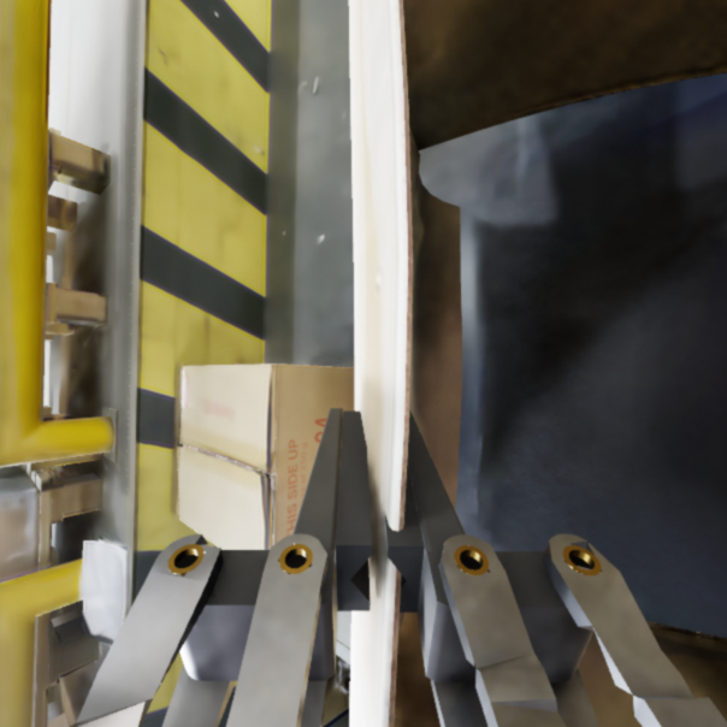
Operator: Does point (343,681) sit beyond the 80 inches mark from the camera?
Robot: No.
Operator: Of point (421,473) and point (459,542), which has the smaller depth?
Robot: Point (459,542).
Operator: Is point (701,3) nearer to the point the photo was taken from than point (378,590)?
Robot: No.
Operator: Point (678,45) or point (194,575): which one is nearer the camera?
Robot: Point (194,575).
